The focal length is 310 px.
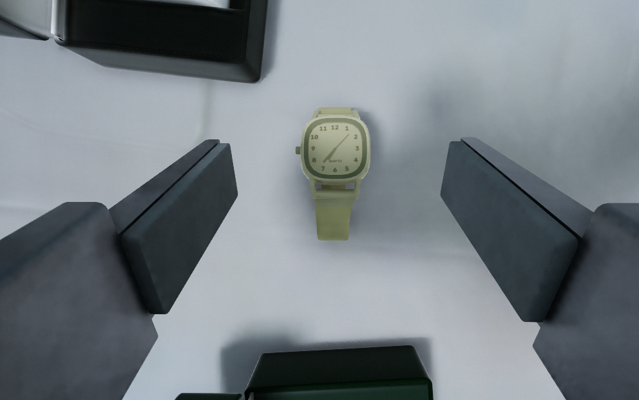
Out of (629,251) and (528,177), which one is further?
(528,177)

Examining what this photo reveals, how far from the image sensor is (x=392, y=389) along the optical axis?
0.553 feet

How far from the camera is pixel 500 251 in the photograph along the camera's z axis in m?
0.06

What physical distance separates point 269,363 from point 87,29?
0.708ft

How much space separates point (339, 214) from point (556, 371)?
0.11 m

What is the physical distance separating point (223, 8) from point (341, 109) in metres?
0.08

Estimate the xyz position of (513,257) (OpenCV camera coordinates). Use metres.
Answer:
(0.035, 0.010, 0.056)

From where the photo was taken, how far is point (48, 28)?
0.532 ft

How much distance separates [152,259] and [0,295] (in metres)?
0.02

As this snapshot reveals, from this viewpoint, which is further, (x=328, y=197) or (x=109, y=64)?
(x=109, y=64)

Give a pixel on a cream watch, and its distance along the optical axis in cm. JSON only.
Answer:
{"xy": [326, 143], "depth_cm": 15.0}

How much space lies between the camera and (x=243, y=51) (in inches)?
6.36

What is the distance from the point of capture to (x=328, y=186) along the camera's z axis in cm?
19.7

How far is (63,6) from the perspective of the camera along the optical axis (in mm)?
163

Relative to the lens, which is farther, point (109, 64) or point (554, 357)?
point (109, 64)

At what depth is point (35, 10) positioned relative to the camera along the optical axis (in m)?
0.16

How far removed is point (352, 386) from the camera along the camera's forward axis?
0.17 metres

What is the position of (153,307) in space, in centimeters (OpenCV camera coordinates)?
(-3.0, 1.9, 5.5)
